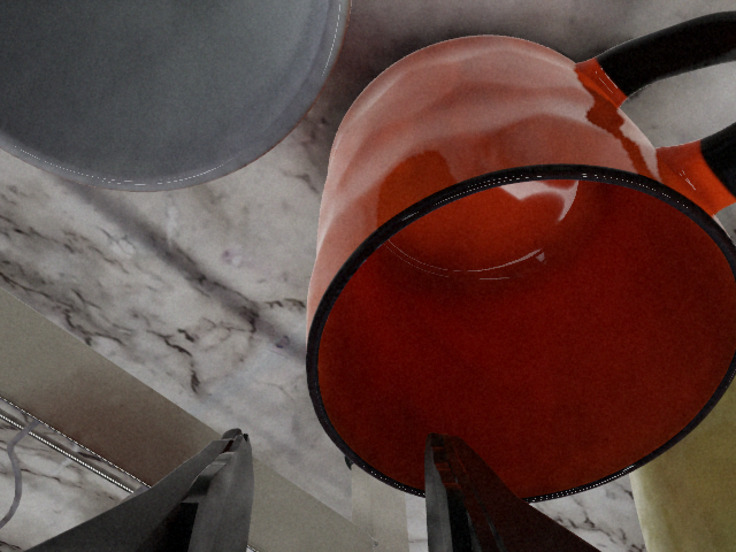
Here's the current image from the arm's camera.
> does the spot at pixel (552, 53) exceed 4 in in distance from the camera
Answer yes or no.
Yes
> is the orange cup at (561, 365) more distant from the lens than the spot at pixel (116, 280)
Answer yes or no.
No
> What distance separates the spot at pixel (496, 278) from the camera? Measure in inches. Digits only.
9.3
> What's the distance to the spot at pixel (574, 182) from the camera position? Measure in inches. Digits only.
8.6
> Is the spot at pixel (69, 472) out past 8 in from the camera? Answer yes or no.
Yes
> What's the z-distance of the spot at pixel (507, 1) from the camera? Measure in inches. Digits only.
7.8
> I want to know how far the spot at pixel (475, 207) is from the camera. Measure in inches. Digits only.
8.8
